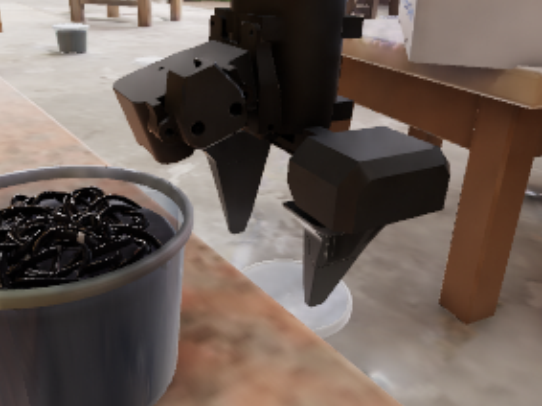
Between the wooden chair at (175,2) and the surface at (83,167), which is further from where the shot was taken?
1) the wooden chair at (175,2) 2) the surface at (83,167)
1) the wooden chair at (175,2)
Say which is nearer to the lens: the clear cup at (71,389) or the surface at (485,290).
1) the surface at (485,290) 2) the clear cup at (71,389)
2) the clear cup at (71,389)
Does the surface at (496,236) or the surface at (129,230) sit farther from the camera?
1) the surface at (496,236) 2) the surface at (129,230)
1) the surface at (496,236)
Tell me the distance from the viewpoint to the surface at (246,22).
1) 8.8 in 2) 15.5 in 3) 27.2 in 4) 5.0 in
1) 8.8 in
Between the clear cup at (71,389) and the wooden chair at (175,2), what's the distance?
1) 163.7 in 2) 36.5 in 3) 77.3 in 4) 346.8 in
3) 77.3 in
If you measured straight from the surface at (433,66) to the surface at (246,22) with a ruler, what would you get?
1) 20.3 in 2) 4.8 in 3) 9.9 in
2) 4.8 in
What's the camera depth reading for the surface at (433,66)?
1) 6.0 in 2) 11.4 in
2) 11.4 in
